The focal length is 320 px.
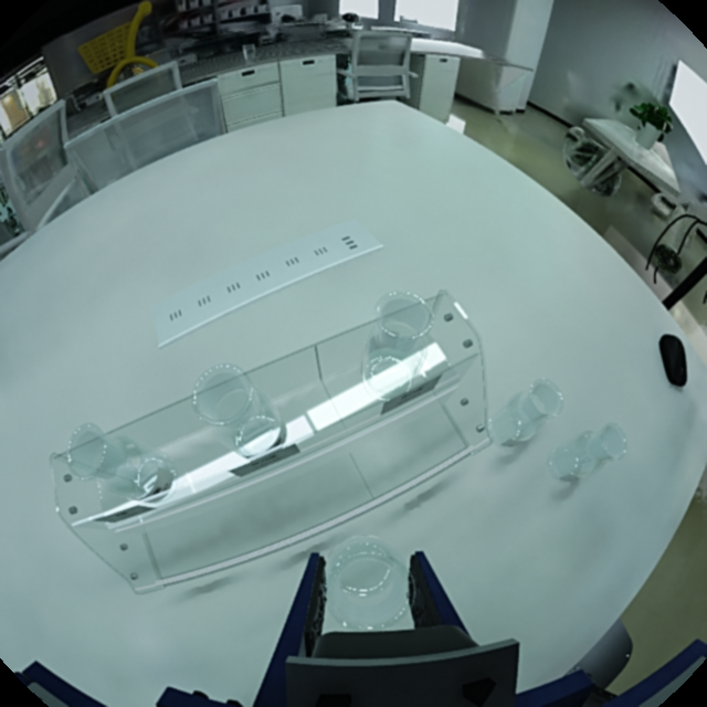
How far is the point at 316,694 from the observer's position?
2.1 cm

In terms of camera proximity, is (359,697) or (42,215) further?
(42,215)

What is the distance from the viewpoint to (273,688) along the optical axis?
4.4 centimetres

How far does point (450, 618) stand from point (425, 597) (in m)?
0.01

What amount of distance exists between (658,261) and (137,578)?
94.9cm

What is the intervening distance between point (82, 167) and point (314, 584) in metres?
1.11

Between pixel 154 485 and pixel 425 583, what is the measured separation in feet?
0.60

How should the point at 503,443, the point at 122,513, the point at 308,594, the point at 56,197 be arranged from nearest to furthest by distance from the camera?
the point at 308,594 < the point at 122,513 < the point at 503,443 < the point at 56,197

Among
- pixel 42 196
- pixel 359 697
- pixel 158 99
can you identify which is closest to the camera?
pixel 359 697

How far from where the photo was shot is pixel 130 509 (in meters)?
0.17

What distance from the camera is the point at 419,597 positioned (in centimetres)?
9.4

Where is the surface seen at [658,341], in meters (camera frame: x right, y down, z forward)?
(0.516, -0.020, 0.369)

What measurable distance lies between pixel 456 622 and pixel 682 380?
555 mm

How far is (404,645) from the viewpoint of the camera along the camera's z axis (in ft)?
0.10

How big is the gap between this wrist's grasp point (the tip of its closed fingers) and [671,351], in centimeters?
55.5

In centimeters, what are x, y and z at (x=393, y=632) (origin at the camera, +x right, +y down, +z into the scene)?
(0.6, 4.3, 3.6)

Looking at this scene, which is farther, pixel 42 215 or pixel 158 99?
pixel 42 215

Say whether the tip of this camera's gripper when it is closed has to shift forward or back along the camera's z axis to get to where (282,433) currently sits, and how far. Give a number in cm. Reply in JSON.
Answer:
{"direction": "forward", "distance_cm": 9.3}

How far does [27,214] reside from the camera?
636 mm

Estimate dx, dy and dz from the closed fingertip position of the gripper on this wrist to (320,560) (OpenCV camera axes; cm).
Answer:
(-2.0, -1.3, -0.3)

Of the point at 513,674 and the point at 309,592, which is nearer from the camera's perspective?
the point at 513,674

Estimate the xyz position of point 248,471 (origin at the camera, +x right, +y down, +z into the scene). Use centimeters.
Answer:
(-7.1, 7.9, 19.8)

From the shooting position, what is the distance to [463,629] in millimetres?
65

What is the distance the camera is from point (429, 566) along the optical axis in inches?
4.17

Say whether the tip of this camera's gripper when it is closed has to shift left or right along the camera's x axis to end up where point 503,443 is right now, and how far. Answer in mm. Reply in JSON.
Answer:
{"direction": "right", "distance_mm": 140}

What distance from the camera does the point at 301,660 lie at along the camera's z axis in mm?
24
